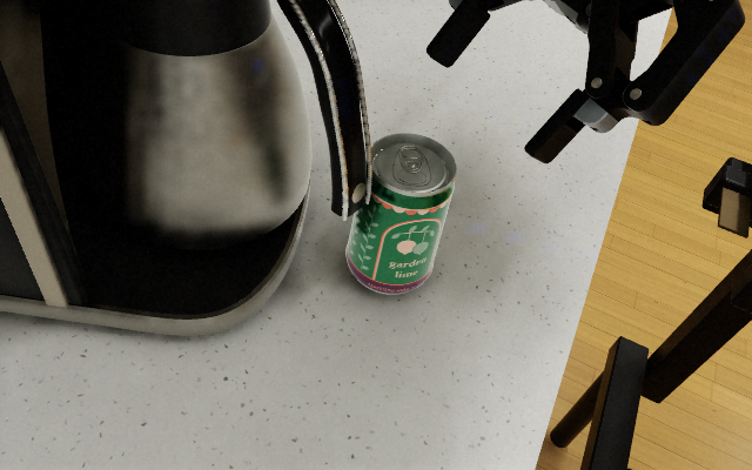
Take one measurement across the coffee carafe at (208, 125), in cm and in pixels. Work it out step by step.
Physical size ≈ 12.5 cm
Edges: (81, 125), (309, 125)
Size in the image = 309 - 81 = 228 px
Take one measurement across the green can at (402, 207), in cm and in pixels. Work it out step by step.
Physical size ≈ 10.1 cm
Edges: (380, 293), (421, 135)
Size in the image = √((421 - 380)² + (293 - 135)²) = 163 px
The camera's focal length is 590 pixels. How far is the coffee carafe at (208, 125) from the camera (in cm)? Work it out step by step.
Depth = focal length × physical size / size in the image = 590 × 12.5 / 228 = 32.3 cm
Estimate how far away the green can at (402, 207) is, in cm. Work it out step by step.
Depth = focal length × physical size / size in the image = 590 × 10.1 / 163 = 36.6 cm
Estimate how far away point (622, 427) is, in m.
0.950
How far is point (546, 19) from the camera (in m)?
0.658
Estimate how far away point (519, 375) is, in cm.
35.3
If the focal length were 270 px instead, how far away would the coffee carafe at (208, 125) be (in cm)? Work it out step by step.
Depth = focal length × physical size / size in the image = 270 × 12.5 / 228 = 14.8 cm
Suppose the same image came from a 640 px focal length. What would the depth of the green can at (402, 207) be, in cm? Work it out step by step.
Depth = focal length × physical size / size in the image = 640 × 10.1 / 163 = 39.7 cm
